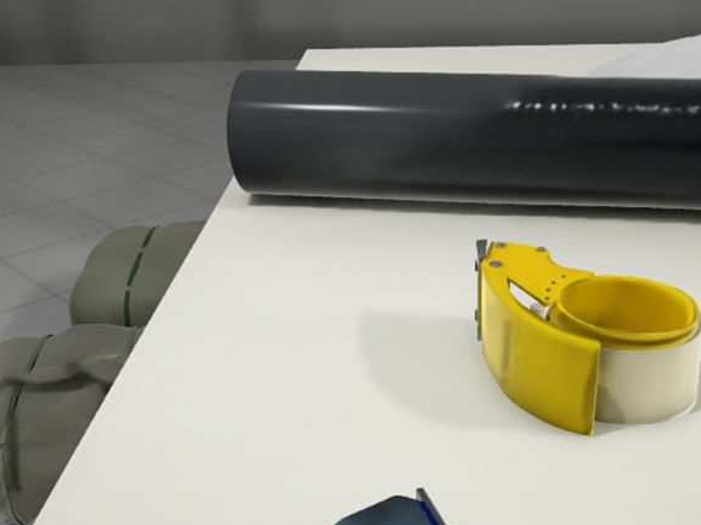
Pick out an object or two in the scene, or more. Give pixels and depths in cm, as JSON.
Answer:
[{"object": "clear tape roll", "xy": [632, 401], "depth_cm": 50.6}, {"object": "black stretch film roll", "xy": [289, 141], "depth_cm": 81.8}, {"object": "yellow tape dispenser", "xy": [569, 374], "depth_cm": 49.6}]

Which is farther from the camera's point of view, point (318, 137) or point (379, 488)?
point (318, 137)

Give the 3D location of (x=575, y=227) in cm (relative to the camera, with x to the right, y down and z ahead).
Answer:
(18.0, -2.8, 78.5)

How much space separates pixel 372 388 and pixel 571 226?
11.88 inches

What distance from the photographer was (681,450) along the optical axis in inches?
19.17

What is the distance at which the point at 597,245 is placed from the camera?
2.451ft

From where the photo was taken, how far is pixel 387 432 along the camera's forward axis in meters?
0.513

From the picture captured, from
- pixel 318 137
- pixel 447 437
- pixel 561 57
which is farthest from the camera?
pixel 561 57

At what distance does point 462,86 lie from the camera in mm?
804

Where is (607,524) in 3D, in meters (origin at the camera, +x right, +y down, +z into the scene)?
(0.116, 0.118, 0.435)

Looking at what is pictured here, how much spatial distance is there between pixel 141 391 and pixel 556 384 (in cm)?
23.5

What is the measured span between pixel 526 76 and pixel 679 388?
0.373 m

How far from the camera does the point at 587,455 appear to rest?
48.6 centimetres

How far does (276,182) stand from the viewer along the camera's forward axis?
2.768ft

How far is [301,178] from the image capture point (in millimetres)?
834

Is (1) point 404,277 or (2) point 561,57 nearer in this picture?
(1) point 404,277

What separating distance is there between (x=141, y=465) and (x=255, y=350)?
0.132 m

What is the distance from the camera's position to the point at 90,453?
0.505m
